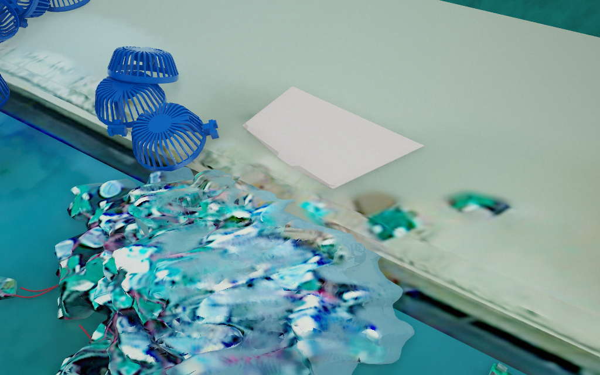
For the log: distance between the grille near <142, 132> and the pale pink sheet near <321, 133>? 201mm.
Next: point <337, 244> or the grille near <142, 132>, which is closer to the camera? Point <337, 244>.
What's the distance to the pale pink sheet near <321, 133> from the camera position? 505mm.
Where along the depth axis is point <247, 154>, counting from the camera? 493mm.
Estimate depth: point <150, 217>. 392mm.
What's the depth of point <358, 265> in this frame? 422mm.
